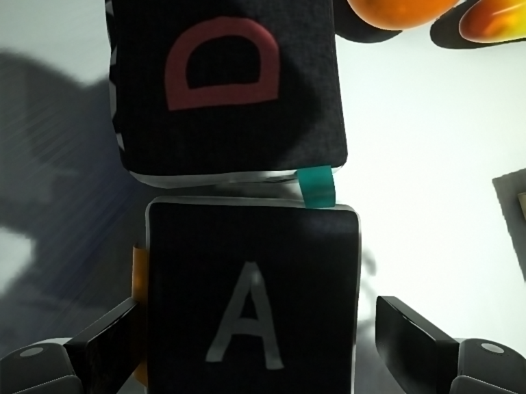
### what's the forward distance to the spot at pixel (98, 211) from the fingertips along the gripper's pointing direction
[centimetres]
5.8 cm.

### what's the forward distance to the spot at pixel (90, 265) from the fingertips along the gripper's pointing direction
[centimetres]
5.9 cm.

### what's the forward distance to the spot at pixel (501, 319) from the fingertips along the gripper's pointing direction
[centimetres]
5.9 cm.

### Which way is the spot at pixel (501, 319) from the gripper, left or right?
It's right for the spot at pixel (501, 319).

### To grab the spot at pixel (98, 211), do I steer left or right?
I'd say left.

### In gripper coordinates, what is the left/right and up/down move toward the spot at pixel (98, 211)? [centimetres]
The gripper should go 10.5 cm left and 3.9 cm up.

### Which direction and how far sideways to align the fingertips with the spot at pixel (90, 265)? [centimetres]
Something like 11.1 cm left.

